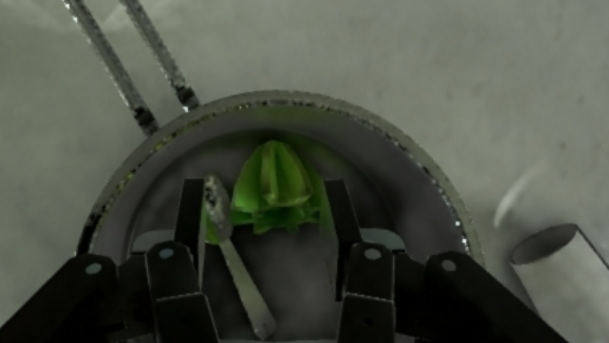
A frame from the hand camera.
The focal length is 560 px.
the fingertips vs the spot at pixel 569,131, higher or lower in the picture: Lower
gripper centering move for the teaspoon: Left by 21 millimeters, then down by 78 millimeters
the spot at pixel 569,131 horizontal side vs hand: Right
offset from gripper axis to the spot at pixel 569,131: Right by 200 millimeters, then down by 48 millimeters
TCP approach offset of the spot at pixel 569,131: 158 millimeters
